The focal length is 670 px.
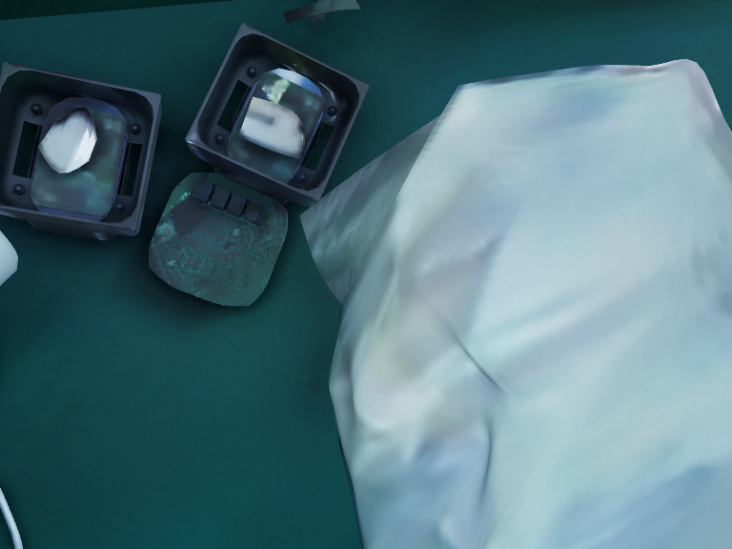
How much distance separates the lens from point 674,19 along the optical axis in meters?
0.564

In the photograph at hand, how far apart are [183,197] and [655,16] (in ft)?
1.360

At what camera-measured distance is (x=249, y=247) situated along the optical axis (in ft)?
1.493

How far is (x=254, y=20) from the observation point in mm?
486

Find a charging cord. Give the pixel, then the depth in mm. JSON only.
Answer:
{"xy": [10, 522], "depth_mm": 413}

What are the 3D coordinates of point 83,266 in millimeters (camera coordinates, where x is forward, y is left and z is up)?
(443, 187, 5)

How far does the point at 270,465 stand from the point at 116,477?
0.099 metres

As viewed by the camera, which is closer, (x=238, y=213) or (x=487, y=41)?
(x=238, y=213)

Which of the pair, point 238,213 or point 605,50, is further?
point 605,50

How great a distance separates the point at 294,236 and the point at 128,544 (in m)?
0.229

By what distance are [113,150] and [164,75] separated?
0.071 meters

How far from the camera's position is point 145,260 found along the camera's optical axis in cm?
45.2

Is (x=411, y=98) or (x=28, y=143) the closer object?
(x=28, y=143)

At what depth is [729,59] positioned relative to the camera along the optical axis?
57.2 centimetres

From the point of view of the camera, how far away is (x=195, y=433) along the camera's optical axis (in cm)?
44.7

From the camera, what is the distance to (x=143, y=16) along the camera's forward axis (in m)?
0.469

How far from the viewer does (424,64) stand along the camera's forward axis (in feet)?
1.677

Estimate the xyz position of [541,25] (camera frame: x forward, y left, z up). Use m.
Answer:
(0.537, -0.141, 0.199)
